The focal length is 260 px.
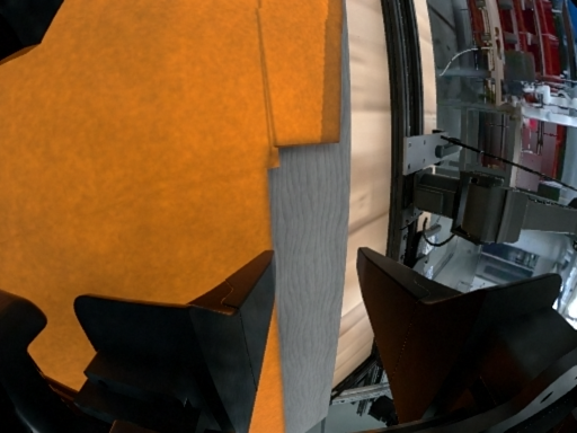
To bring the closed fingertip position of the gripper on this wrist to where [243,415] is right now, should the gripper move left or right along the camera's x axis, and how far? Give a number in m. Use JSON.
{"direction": "left", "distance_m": 0.024}

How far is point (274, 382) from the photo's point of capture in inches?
6.60

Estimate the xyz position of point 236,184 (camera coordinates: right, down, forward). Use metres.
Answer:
(-0.023, -0.014, 0.112)

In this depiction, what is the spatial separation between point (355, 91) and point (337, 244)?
0.18 meters

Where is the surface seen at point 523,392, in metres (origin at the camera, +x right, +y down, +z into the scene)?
(0.037, 0.027, 0.022)

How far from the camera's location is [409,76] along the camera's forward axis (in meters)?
0.32

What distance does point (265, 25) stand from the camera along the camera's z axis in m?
0.10

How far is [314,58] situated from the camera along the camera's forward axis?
4.70 inches

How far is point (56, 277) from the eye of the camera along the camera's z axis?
69 millimetres

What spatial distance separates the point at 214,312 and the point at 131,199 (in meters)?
0.06

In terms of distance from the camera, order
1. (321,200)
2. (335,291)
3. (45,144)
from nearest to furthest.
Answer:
(45,144) < (321,200) < (335,291)

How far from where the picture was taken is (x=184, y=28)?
0.08m

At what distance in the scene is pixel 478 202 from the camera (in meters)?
0.25

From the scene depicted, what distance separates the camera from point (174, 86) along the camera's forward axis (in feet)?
0.27

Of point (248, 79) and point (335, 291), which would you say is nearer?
point (248, 79)

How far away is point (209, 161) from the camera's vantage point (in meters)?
0.10

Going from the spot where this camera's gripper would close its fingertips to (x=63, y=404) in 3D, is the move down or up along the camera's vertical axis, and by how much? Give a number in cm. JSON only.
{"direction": "down", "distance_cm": 1.9}

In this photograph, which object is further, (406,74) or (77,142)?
(406,74)

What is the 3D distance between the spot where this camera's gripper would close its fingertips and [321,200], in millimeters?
54

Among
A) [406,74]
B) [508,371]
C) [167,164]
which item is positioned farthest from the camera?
[406,74]

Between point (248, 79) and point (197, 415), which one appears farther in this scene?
point (248, 79)

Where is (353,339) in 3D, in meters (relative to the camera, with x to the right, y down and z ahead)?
(0.112, 0.214, 0.411)

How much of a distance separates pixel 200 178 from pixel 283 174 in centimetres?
4.6

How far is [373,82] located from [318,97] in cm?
20.1

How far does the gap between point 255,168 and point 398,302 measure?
3.24 inches

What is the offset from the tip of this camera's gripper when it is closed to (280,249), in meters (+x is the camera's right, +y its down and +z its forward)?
(-0.017, -0.001, 0.033)

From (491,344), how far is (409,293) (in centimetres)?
2.8
